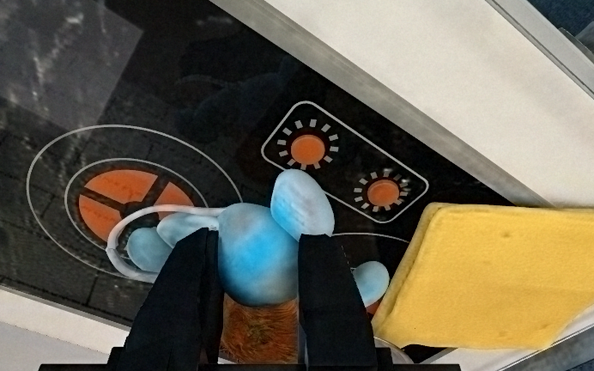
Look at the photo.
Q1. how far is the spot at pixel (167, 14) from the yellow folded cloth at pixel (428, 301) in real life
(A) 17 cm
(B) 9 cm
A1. A

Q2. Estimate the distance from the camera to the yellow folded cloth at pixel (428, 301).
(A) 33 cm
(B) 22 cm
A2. B

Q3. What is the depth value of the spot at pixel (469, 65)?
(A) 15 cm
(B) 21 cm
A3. A

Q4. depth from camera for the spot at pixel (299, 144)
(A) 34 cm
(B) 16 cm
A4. B

